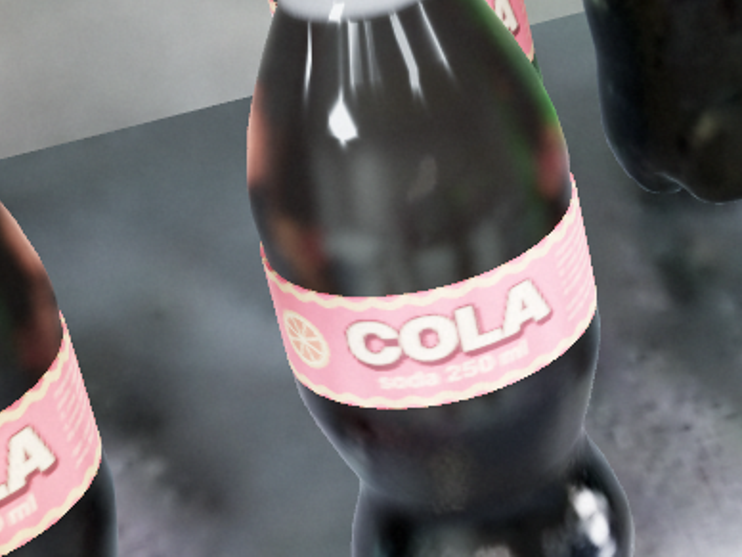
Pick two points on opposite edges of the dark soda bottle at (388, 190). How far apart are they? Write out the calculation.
True size ≈ 5.6 cm
Endpoints: (252, 217), (567, 156)
Apparent size = √((567 − 252)² + (217 − 156)²) = 321 px
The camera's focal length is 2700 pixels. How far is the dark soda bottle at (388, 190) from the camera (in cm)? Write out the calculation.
Distance = focal length × true size / apparent size = 2700 × 5.6 / 321 = 47.1 cm
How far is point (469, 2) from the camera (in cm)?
46.3
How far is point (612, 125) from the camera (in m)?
0.652
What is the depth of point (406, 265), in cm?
45.7
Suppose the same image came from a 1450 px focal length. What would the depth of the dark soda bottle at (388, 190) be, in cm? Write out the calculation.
Distance = focal length × true size / apparent size = 1450 × 5.6 / 321 = 25.3 cm
